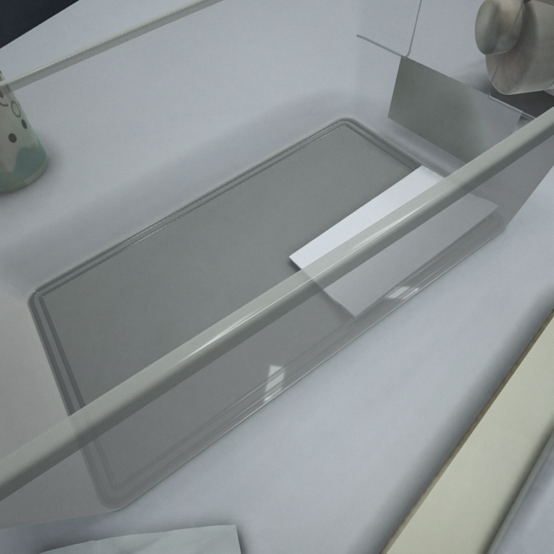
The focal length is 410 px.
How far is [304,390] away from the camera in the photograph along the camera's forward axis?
217 millimetres

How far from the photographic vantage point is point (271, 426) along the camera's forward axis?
0.684ft

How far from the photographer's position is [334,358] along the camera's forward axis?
0.225 metres

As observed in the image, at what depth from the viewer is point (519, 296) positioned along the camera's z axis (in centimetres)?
23.1

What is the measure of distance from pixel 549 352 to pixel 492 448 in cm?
4.9

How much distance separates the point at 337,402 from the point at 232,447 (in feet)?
0.191

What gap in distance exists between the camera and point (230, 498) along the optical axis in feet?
0.630

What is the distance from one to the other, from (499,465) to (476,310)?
0.336ft

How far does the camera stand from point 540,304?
0.744 ft

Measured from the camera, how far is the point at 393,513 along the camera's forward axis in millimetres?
180

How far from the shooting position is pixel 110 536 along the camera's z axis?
190mm

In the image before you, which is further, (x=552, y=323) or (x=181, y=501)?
(x=181, y=501)

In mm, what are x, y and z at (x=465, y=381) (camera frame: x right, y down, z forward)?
(97, 53, 209)

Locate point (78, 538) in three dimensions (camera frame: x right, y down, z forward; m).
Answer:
(-0.093, 0.123, 0.191)

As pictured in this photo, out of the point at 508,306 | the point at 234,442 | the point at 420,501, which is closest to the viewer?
the point at 420,501

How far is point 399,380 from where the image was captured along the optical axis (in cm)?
21.3

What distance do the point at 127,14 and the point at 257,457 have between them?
566 mm

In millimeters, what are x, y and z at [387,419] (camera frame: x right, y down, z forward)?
(55, 71, 203)

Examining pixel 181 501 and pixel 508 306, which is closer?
pixel 181 501

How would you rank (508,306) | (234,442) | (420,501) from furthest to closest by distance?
(508,306) → (234,442) → (420,501)

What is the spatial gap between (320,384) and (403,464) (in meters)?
0.054

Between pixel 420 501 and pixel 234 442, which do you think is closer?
pixel 420 501

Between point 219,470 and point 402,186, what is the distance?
0.704 ft
